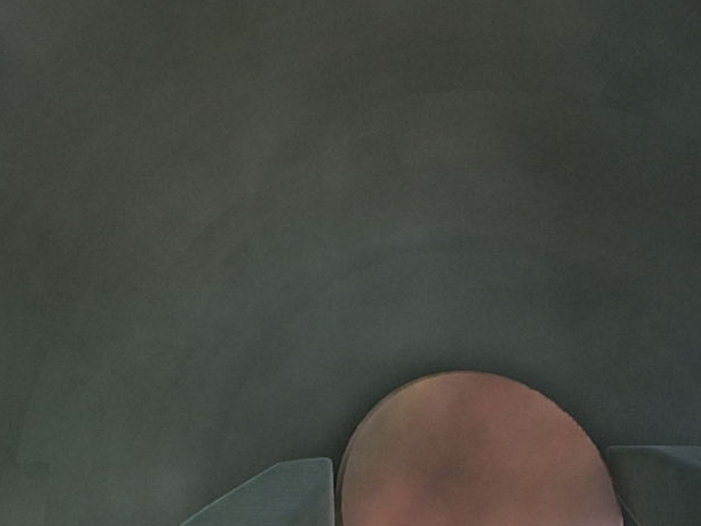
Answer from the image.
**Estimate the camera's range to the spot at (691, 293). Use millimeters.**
About 164 millimeters.

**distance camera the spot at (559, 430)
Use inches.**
About 5.8 inches.

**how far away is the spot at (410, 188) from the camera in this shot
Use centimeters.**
About 16.9 centimeters.

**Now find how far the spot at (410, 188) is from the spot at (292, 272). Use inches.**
About 1.5 inches.

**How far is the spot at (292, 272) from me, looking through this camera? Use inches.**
About 6.7 inches.

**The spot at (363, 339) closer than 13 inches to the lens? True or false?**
True.

